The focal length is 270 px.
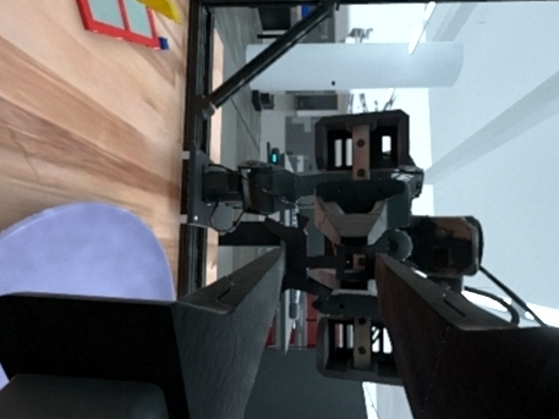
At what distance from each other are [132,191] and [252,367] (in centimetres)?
33.5

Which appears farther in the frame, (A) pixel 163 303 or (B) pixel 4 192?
(B) pixel 4 192

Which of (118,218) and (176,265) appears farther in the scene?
(176,265)

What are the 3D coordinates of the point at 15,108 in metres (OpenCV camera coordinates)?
(-0.193, -0.073, 0.231)

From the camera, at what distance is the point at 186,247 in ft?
1.52

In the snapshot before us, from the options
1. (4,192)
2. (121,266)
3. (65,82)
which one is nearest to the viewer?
(4,192)

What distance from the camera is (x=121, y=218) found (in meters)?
0.29

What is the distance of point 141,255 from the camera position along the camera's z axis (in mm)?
340

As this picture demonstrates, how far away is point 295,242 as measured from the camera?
11.1 centimetres

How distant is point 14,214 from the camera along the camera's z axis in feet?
0.74

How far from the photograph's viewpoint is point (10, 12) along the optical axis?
232mm

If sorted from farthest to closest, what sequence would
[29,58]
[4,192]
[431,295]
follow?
[29,58], [4,192], [431,295]

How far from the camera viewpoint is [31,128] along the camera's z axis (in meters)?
0.24

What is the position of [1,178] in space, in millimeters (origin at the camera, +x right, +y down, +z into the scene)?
(-194, -20, 219)

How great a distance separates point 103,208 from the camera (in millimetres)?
263

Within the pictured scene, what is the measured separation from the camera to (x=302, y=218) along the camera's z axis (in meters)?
0.11

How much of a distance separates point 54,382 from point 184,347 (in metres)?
0.02

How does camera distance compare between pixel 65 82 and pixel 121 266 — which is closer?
pixel 65 82

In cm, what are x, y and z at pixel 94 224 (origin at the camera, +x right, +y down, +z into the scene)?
(-16.9, 1.6, 27.6)

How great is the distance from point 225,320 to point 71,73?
1.051ft

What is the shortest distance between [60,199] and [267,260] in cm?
25.2

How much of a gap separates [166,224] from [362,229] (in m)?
0.38

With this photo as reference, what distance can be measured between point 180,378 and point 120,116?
1.201ft
